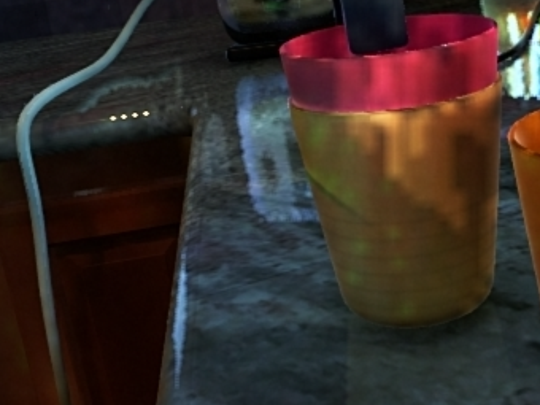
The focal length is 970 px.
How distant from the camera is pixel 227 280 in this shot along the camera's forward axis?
0.425 m

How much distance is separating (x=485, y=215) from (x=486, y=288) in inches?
1.20

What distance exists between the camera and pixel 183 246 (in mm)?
486

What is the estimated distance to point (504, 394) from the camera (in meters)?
0.295

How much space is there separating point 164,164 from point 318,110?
1.923 feet

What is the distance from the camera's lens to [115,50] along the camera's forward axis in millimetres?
1042

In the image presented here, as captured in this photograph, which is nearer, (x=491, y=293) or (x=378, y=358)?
(x=378, y=358)

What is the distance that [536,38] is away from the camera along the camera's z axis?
86.8 cm

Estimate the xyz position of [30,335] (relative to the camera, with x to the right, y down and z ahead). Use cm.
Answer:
(-21.6, 12.2, 92.0)

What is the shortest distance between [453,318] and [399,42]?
0.334 feet

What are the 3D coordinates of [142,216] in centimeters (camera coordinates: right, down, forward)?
(-11.3, 1.3, 89.0)

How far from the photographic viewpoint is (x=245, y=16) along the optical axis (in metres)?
0.940

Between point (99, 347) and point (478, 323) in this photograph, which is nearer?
point (478, 323)

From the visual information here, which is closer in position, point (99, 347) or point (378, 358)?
point (378, 358)

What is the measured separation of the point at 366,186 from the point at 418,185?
0.018 metres

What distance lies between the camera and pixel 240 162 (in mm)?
608

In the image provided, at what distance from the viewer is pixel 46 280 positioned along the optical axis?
85.2cm
